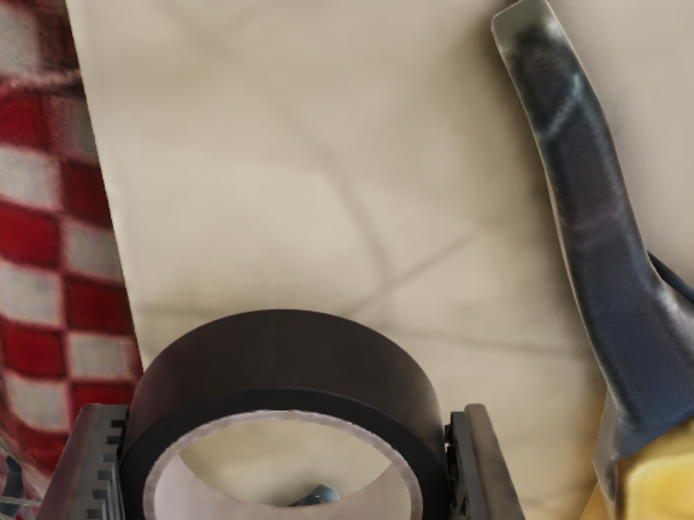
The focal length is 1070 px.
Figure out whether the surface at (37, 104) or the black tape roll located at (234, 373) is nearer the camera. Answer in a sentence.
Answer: Between the surface at (37, 104) and the black tape roll located at (234, 373), the nearer to the camera turns out to be the black tape roll located at (234, 373).
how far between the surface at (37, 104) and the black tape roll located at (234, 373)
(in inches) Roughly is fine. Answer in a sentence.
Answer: The distance of the surface at (37, 104) from the black tape roll located at (234, 373) is about 3 in.
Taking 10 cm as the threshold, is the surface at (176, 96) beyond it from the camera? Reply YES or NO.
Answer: YES.
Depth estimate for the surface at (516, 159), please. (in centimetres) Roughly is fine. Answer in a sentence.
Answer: The surface at (516, 159) has a depth from the camera of 17 cm.
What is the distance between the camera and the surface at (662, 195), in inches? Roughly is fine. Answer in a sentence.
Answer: The surface at (662, 195) lies at roughly 7 in from the camera.
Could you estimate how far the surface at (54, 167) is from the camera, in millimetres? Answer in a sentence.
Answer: The surface at (54, 167) sits 194 mm from the camera.
